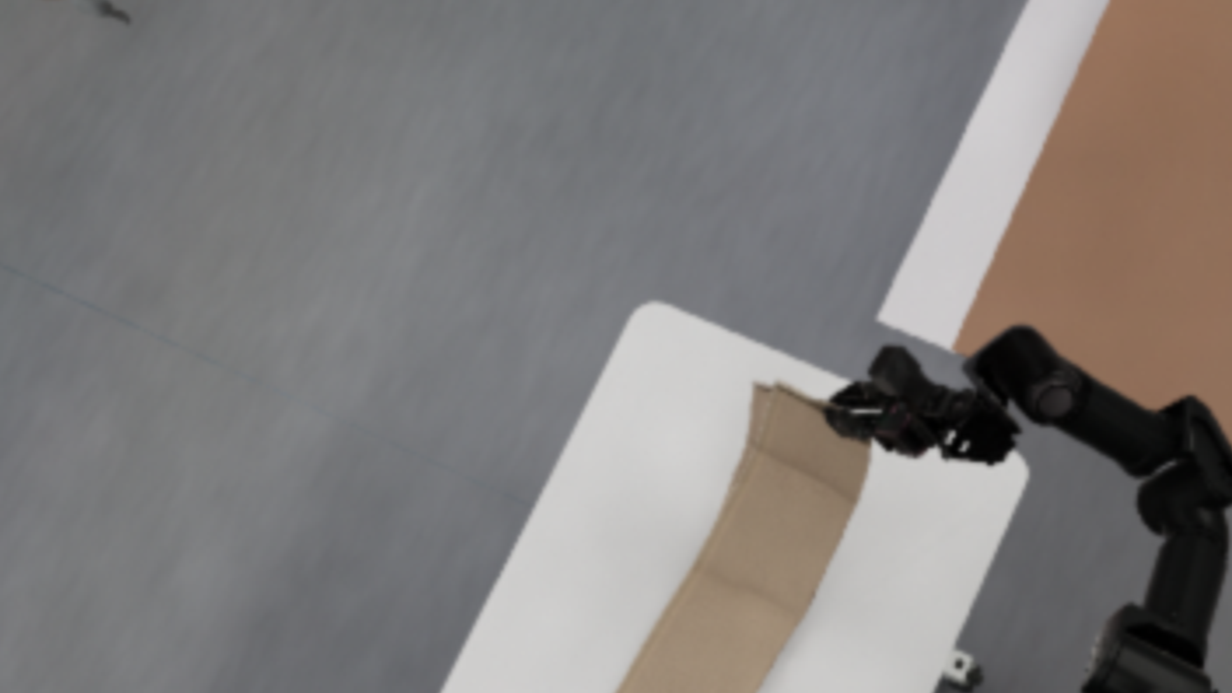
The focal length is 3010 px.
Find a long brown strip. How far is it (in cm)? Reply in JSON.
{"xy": [757, 551], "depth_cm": 401.9}
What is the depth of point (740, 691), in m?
3.988
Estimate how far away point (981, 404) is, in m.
3.544
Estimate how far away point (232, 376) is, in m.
5.041
